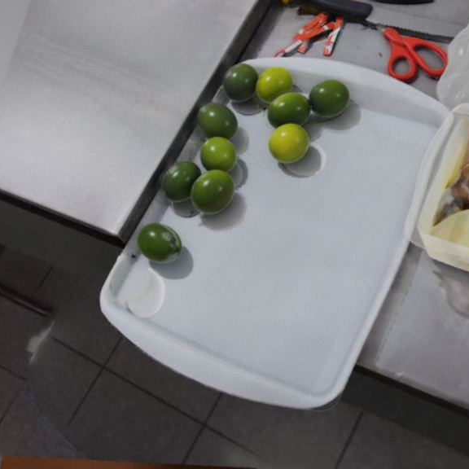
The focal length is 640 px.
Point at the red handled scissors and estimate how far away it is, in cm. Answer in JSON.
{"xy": [405, 51], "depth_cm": 87.4}
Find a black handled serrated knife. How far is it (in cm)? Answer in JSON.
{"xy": [444, 29], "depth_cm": 87.0}
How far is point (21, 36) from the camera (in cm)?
103.4
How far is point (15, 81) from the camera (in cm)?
99.0
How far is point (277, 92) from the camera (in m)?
0.86
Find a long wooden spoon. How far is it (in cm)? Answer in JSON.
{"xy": [449, 199], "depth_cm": 71.9}
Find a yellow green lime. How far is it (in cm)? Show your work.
Position in the image: (288, 146)
Opposite edges: (268, 143), (308, 143)
Size in pixels = 308 - 268 = 40 px
True size ≈ 5.0 cm
Depth = focal length · true size / size in pixels = 640 · 5.0 / 40 = 80.0 cm
